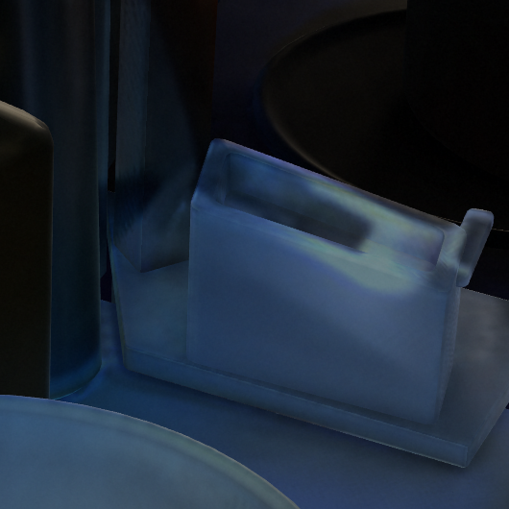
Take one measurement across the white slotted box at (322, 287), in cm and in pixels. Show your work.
Physical span ≈ 8.4 cm
Opposite edges: (285, 415), (352, 186)
Span in the image = √((352 - 285)² + (415 - 186)²) = 239 px
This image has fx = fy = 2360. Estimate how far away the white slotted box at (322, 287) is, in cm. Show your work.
Distance = focal length × physical span / span in the image = 2360 × 8.4 / 239 = 82.9 cm
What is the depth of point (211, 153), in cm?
83.2
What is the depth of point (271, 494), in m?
0.514
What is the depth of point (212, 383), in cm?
83.6
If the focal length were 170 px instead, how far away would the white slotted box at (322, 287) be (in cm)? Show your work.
Distance = focal length × physical span / span in the image = 170 × 8.4 / 239 = 6.0 cm
